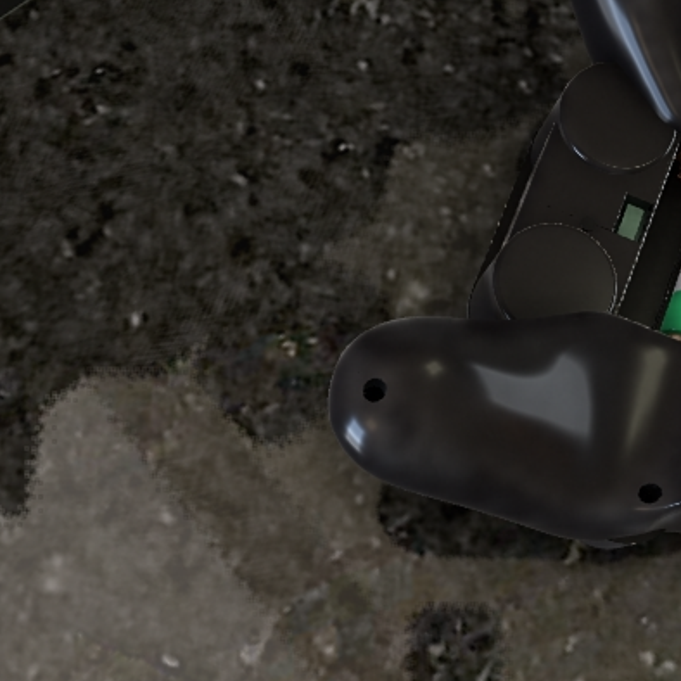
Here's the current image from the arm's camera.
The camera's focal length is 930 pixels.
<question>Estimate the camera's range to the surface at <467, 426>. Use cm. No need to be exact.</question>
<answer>17 centimeters</answer>
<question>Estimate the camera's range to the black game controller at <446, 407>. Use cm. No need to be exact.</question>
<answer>17 centimeters</answer>
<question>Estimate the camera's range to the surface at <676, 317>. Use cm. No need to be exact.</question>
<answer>20 centimeters</answer>
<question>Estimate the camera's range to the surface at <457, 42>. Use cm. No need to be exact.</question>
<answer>27 centimeters</answer>
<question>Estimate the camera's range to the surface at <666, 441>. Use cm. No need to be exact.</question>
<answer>19 centimeters</answer>
